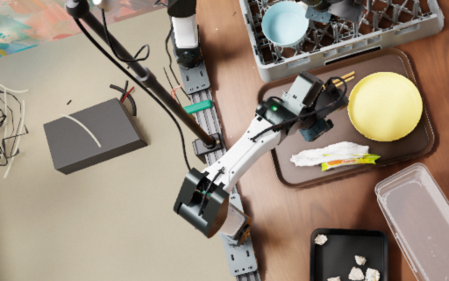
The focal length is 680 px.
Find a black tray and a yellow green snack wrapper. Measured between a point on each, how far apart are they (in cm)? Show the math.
Black tray: at (330, 255), depth ≈ 169.3 cm
Yellow green snack wrapper: at (334, 163), depth ≈ 174.2 cm
Offset in the image plane ≈ 22.7 cm
Depth offset = 174.2 - 169.3 = 4.9 cm
Straight-line distance = √(offset in the image plane² + depth offset²) = √(22.7² + 4.9²) = 23.2 cm
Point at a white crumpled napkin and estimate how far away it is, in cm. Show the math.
Location: (299, 160)
Opposite edges: (290, 160), (368, 146)
Size in the image = √((368 - 290)² + (160 - 146)²) = 79 px
Actual size ≈ 20.1 cm
Distance from the camera = focal length × actual size / size in the image = 680 × 20.1 / 79 = 173.0 cm
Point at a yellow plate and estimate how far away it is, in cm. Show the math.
Location: (395, 118)
Opposite edges: (385, 72), (385, 141)
Size in the image = 141 - 72 = 69 px
Actual size ≈ 18.2 cm
Distance from the camera = focal length × actual size / size in the image = 680 × 18.2 / 69 = 179.4 cm
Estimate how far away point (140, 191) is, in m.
2.642
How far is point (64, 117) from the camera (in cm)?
267.8
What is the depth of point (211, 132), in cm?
182.2
